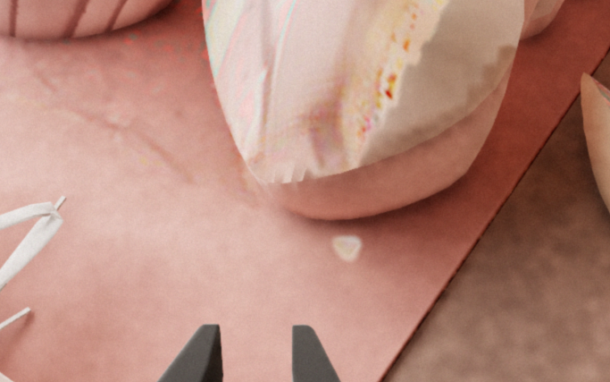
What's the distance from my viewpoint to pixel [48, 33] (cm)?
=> 46 cm.
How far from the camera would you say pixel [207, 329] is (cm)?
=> 12 cm.
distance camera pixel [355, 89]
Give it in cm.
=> 30 cm.
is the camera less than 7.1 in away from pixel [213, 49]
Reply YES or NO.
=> NO.
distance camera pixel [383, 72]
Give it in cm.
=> 30 cm.
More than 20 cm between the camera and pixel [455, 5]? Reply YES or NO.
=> YES.
